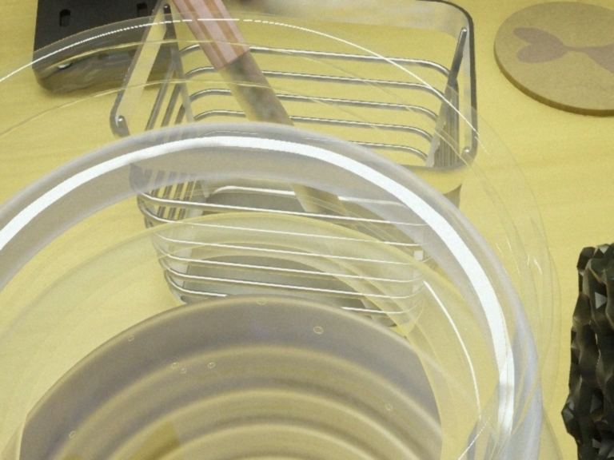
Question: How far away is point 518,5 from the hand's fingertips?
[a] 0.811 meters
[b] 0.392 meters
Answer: b

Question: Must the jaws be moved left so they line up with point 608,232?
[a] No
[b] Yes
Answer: a

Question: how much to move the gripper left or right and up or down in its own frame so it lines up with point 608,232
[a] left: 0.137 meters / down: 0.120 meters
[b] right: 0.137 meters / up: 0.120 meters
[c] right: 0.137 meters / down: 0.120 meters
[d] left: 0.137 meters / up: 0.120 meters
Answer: c

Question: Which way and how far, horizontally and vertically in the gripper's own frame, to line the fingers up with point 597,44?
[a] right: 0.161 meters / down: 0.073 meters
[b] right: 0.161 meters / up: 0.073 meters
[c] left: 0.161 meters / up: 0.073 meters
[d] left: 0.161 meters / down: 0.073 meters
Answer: a

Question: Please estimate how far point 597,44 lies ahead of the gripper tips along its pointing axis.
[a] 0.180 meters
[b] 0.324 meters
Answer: b

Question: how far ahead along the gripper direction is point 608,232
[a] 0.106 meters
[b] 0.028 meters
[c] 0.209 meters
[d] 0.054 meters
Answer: c

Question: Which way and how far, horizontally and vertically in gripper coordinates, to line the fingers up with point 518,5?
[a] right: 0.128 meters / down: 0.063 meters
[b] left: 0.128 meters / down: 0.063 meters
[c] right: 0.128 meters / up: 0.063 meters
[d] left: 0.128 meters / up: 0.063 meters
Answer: a

